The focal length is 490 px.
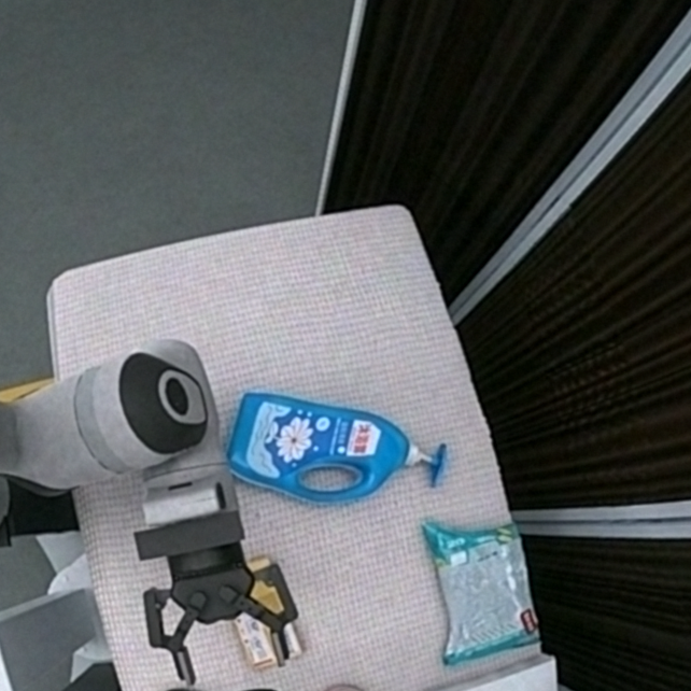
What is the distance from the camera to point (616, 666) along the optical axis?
29.02 inches

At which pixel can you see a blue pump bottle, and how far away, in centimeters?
(298, 432), 62.9 centimeters

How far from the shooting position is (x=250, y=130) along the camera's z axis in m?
1.703

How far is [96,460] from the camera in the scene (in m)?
0.338

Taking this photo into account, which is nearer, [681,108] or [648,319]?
[681,108]

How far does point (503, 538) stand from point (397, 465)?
203mm

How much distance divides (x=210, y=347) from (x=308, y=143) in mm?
1263

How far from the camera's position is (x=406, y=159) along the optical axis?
3.224 ft

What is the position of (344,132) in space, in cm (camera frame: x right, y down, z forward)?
(0.9, -48.6, 105.0)

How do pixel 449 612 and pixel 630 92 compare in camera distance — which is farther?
pixel 449 612

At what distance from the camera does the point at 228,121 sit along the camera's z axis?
1.706 meters

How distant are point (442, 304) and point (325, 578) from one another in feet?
1.535

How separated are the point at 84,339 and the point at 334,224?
1.481 ft

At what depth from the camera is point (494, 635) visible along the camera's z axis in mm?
610

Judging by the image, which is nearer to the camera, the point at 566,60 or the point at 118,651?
the point at 118,651

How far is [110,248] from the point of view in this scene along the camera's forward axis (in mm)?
1459

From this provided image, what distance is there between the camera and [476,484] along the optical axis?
71.2 cm

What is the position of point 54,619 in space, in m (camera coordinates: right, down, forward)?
(-0.528, 0.503, 0.684)
